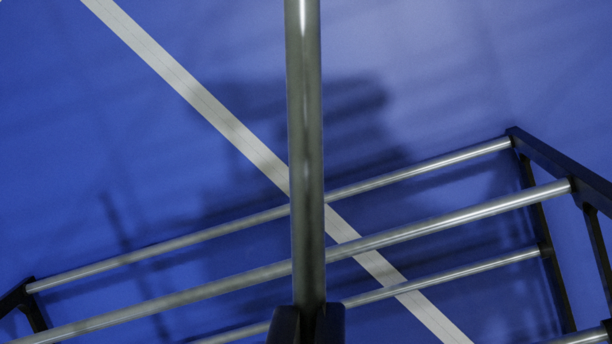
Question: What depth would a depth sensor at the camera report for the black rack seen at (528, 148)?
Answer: The depth is 16.1 inches.

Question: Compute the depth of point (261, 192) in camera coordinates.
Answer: I'd estimate 19.5 inches.

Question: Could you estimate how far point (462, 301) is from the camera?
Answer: Close to 19.8 inches.

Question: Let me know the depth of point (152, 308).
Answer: 14.1 inches or so.

